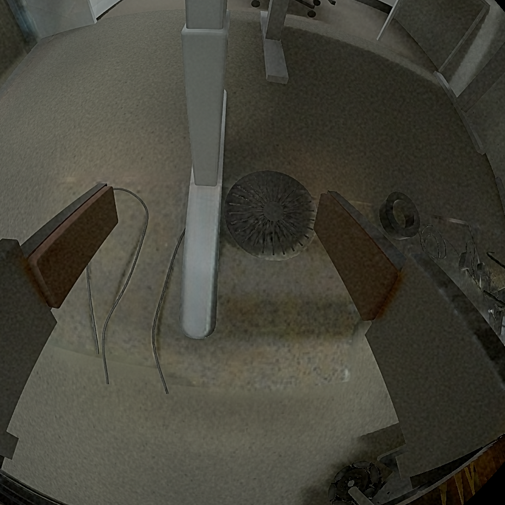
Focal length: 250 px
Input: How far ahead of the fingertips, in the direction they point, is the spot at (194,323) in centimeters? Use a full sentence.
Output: Ignoring sideways offset, the spot at (194,323) is ahead of the fingertips along the approach axis by 21.9 centimeters.
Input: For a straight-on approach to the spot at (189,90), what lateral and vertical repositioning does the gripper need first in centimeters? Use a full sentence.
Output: To point right at the spot at (189,90), I need to shift 4.4 centimeters left and 5.3 centimeters up.
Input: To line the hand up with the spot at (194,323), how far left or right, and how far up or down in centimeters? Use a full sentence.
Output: The planar move that aligns the end effector with the spot at (194,323) is 5.8 centimeters left and 33.7 centimeters down.
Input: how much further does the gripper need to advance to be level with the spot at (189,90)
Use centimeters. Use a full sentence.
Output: The remaining forward travel before the fingers are even with the spot at (189,90) is 25.6 centimeters.
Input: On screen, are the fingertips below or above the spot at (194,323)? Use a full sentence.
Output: In the camera image, the fingertips are above the spot at (194,323).
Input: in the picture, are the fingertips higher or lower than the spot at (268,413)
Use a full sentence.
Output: The fingertips are higher in the picture.
